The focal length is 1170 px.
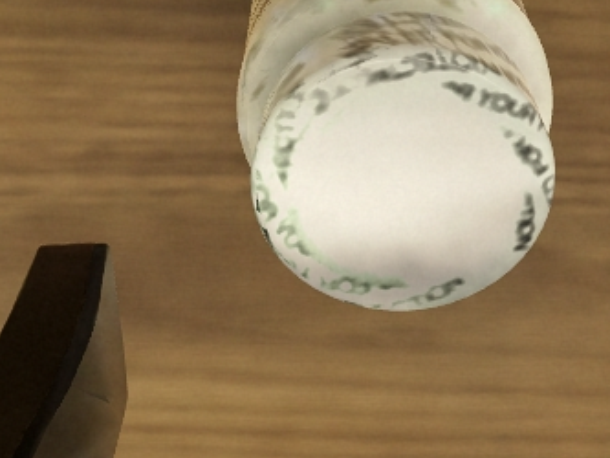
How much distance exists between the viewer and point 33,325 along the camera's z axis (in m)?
0.108

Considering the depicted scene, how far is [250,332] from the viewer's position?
0.870 feet

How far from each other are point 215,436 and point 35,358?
18.1 centimetres

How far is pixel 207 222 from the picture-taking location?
25.1 centimetres

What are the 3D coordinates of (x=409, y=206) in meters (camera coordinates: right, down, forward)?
(0.014, -0.003, 0.152)

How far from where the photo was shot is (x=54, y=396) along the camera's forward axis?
100 mm

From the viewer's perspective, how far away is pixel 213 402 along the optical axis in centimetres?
27.6

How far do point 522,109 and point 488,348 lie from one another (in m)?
0.131

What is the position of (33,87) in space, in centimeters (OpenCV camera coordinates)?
(-5.4, -2.8, 23.5)

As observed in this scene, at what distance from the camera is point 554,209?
0.248m

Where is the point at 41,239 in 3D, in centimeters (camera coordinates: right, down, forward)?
(-5.7, 0.2, 25.3)

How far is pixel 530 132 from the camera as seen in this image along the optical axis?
0.146 meters

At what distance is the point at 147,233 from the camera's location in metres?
0.252

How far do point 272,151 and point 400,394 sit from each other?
138 millimetres

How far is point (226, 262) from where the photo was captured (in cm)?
25.6

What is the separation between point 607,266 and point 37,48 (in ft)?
0.422
